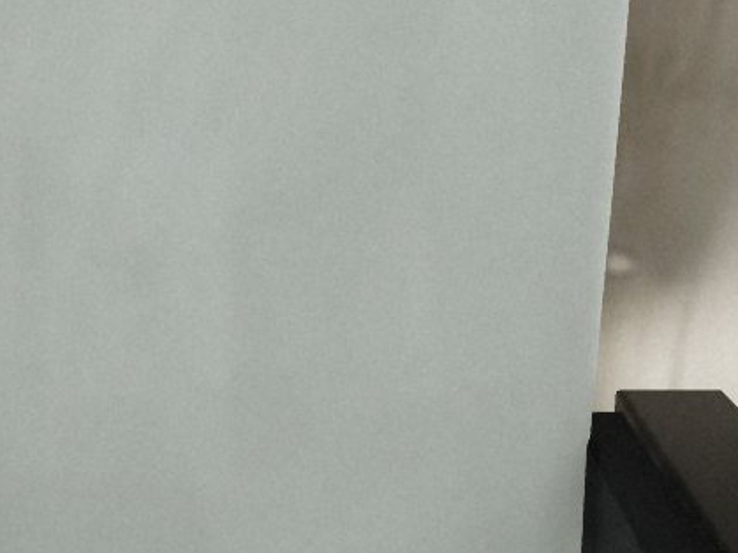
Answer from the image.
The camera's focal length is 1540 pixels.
Prompt: What's the 3D distance the spot at pixel (x=192, y=437) to the spot at pixel (x=490, y=402)? (in inches)
Response: About 0.6 inches

Prompt: Guess how far the spot at pixel (x=569, y=441) is from the lens. (in inches)
Response: About 3.3 inches

Prompt: How far does the camera sit from the spot at pixel (x=490, y=402)? (in inches)
Response: About 3.2 inches

Prompt: The spot at pixel (x=0, y=169) is how far from the camera? (in inches)
Response: About 3.1 inches

